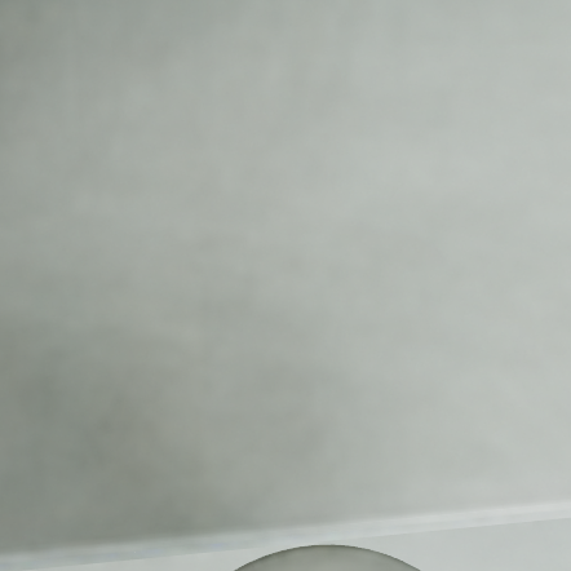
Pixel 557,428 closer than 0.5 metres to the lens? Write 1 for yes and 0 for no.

1

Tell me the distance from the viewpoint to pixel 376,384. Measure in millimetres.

It's about 278 millimetres away.

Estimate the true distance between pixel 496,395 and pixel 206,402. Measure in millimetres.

64 millimetres

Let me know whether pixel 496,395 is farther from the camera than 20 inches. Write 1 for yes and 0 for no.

0

